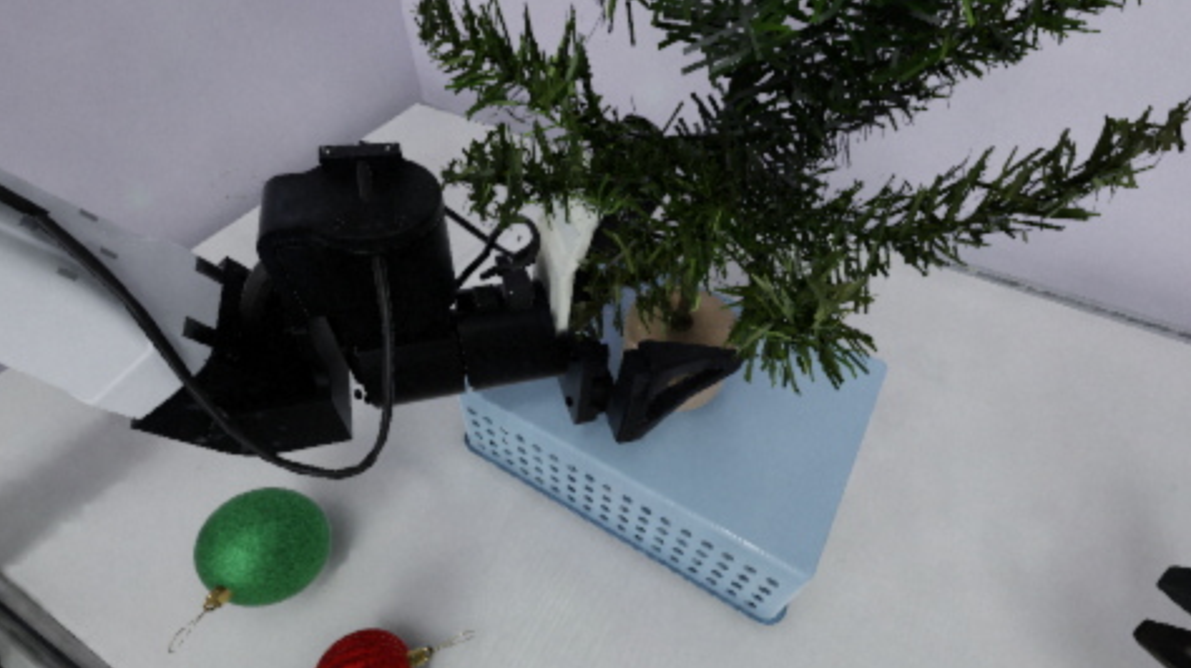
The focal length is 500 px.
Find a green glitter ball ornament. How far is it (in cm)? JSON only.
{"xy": [237, 541], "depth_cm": 30.4}
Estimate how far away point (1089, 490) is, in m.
0.41
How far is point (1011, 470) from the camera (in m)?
0.42
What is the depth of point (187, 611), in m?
0.35
